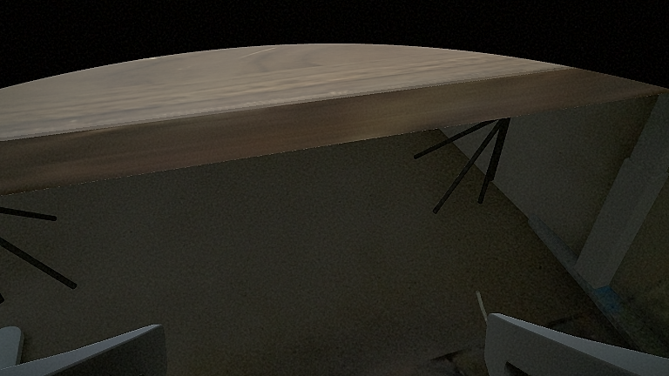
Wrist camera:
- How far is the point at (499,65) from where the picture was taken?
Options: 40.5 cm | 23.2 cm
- 23.2 cm
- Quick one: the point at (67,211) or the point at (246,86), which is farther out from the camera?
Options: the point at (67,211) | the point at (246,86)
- the point at (67,211)
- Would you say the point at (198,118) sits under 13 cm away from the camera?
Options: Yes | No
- No
